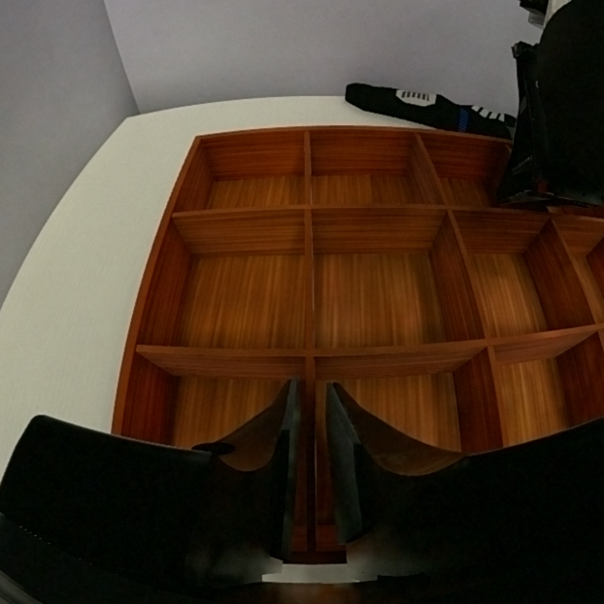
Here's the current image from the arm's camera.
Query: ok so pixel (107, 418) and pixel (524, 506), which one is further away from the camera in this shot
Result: pixel (107, 418)
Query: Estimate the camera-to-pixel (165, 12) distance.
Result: approximately 27.7 centimeters
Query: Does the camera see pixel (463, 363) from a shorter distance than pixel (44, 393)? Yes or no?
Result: yes
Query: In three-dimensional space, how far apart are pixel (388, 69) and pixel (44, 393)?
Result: approximately 55.8 centimeters
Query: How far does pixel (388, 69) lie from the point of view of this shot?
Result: approximately 36.2 centimeters
